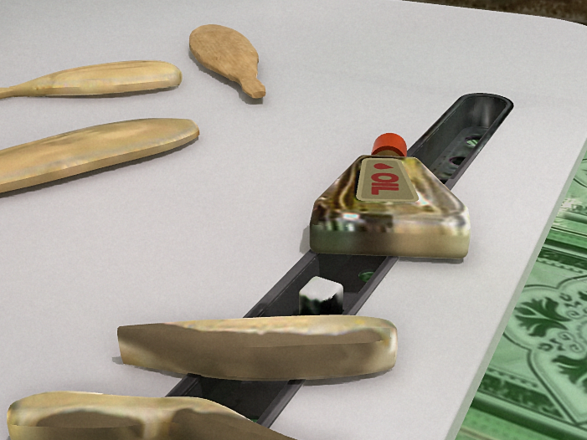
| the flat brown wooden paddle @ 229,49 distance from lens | 32 cm |
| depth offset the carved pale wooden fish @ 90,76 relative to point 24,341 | 14 cm |
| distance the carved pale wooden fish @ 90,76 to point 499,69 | 19 cm |
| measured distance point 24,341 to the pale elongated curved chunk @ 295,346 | 6 cm |
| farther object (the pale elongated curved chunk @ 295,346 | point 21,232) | Point 21,232 |
